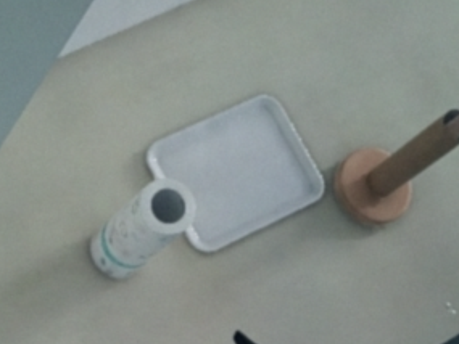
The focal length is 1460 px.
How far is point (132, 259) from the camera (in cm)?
212.2
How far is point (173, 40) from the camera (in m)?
2.36
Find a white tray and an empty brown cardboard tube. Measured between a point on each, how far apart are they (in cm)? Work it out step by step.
White tray: at (239, 188), depth ~ 231.9 cm
Empty brown cardboard tube: at (434, 148), depth ~ 217.8 cm
Gap across the image ~ 27.9 cm
Depth gap = 231.9 - 217.8 = 14.1 cm
Distance = sqrt(gap across the image**2 + depth gap**2) = sqrt(27.9**2 + 14.1**2) = 31.3 cm
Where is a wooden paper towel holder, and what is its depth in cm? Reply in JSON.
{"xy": [356, 198], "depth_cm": 235.0}
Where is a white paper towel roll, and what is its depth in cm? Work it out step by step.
Location: (173, 209)
Edge pixels: (124, 206), (161, 248)
Size in the image = sqrt((161 - 124)**2 + (248 - 206)**2) = 56 px
Real size ~ 8.0 cm
Depth = focal length * real size / size in the image = 1460 * 8.0 / 56 = 208.6 cm
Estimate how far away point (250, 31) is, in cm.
240.8
